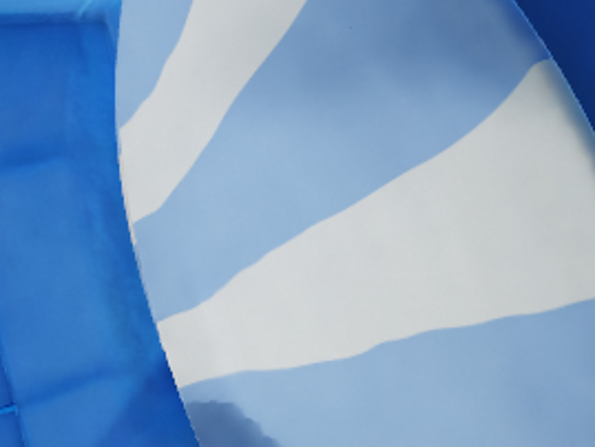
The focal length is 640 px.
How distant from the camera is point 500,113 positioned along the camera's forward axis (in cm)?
8.2

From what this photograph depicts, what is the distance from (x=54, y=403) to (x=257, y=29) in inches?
7.49

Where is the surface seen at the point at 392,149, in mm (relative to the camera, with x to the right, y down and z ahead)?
(15, -12, 108)

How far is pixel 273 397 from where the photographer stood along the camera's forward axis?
181 millimetres

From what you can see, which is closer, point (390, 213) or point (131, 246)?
point (390, 213)

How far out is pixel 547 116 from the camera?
7.2 cm

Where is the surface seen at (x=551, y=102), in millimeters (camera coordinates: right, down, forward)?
(27, -13, 70)

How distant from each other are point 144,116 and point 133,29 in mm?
31

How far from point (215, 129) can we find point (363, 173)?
0.210ft

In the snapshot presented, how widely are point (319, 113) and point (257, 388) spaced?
0.098 m

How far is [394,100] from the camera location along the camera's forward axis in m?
0.104

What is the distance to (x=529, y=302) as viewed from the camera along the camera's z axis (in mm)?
89

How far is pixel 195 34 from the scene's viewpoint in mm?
164

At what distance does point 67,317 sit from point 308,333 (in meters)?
0.144

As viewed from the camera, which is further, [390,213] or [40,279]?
[40,279]

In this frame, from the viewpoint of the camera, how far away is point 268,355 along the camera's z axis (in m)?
0.177

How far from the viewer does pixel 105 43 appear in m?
0.257

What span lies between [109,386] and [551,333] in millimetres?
220

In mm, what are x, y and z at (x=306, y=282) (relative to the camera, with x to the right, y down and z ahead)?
(2, 13, 147)

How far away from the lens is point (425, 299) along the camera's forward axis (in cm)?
11.0
